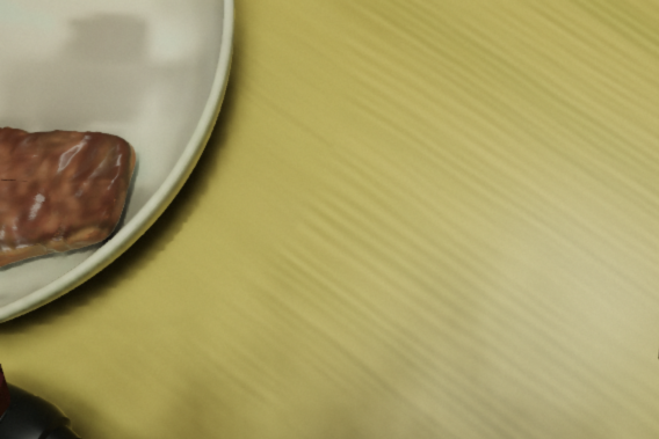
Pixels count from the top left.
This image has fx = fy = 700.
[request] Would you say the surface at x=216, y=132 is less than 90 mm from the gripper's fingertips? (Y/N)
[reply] N
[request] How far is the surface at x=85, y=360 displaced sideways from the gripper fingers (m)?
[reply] Left: 0.08 m
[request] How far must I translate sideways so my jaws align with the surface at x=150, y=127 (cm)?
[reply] Left: 6 cm
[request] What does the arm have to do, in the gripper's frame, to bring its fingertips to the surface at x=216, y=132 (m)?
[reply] Left: 0.04 m, down: 0.02 m, forward: 0.19 m
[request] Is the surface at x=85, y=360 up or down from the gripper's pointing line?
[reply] Down
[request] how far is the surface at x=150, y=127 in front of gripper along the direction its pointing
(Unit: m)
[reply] About 0.18 m
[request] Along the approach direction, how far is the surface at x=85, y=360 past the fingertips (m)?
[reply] About 0.14 m
